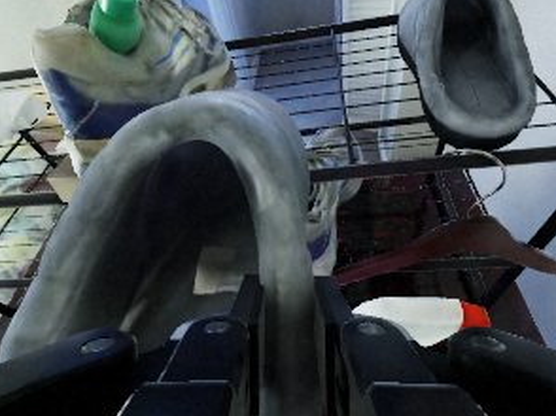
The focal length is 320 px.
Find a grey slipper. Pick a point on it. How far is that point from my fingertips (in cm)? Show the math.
Where the fingertips would meet: pixel (290, 306), depth ≈ 10.6 cm
Grey slipper: pixel (452, 25), depth ≈ 36.1 cm
Ahead = object depth - fingertip depth = 36.1 - 10.6 = 25.5 cm
Right of the fingertips ≈ 19.0 cm
Down from the fingertips ≈ -23.7 cm
Straight-line distance = √(ahead² + right² + down²) = √(25.5² + 19.0² + (-23.7)²) = 39.7 cm
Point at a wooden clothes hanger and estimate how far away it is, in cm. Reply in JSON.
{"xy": [451, 239], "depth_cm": 30.9}
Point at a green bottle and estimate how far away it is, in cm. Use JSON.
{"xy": [116, 46], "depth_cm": 22.0}
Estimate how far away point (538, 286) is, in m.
0.835
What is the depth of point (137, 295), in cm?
13.1
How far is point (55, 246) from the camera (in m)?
0.100
